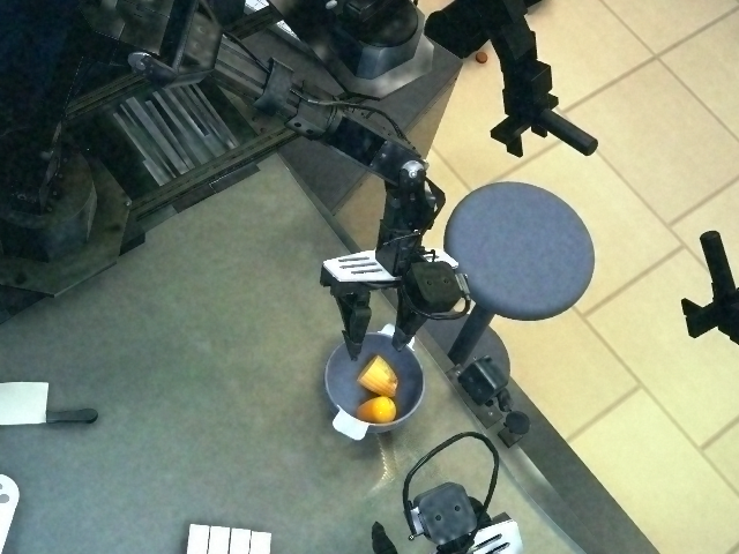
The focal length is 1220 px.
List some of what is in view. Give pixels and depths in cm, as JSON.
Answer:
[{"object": "cleaver", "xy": [19, 409], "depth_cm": 138.2}]

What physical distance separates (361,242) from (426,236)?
0.257 metres

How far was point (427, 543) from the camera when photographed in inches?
55.01

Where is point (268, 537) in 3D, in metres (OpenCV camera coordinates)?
(-0.110, 0.283, 1.330)

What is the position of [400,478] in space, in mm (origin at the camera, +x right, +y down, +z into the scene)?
(36, 235, 1429)

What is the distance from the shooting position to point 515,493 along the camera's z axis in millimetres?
1446

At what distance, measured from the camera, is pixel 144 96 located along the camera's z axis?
1.622 m

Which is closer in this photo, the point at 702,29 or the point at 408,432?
the point at 408,432

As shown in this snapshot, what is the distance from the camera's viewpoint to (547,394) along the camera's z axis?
2378 millimetres

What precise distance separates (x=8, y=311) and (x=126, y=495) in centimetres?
25.9

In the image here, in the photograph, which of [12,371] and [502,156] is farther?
[502,156]

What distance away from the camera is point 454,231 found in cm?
195.5

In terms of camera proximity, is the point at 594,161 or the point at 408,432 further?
the point at 594,161

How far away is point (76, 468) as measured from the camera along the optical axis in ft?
4.482

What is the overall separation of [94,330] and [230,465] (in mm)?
231

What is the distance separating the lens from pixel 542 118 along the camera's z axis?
1512mm

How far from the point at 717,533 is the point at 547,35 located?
1.189 meters

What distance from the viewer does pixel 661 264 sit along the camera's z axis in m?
2.572
